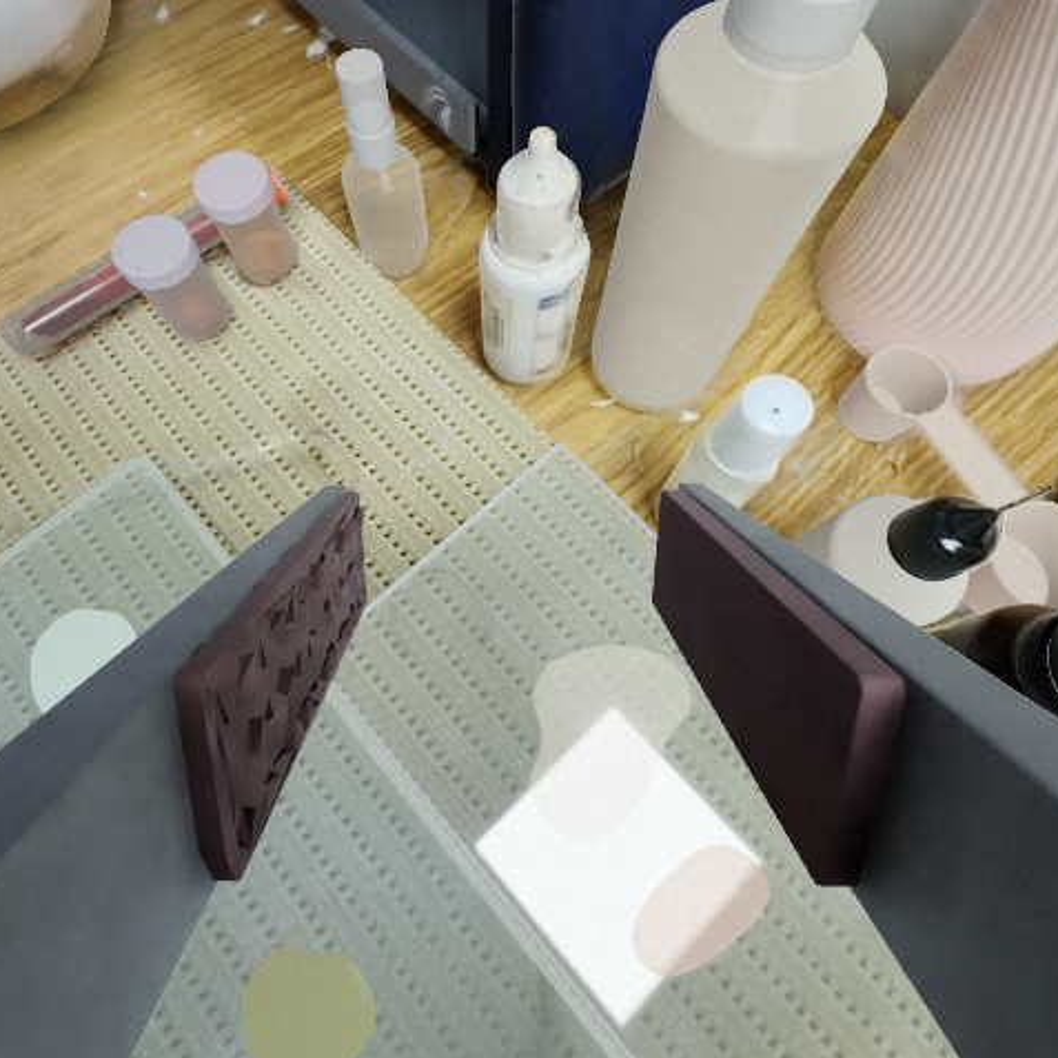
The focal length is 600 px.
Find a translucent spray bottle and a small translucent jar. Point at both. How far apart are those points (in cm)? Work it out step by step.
Translucent spray bottle: at (389, 191), depth ≈ 18.4 cm
Small translucent jar: at (149, 251), depth ≈ 17.9 cm
Offset in the image plane ≈ 7.3 cm
Depth offset = 18.4 - 17.9 = 0.5 cm
Straight-line distance = √(offset in the image plane² + depth offset²) = √(7.3² + 0.5²) = 7.3 cm
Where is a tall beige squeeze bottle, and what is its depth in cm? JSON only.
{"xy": [721, 227], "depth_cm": 12.7}
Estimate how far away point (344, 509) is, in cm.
8.6
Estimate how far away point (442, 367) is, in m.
0.203
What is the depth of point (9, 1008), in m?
0.029
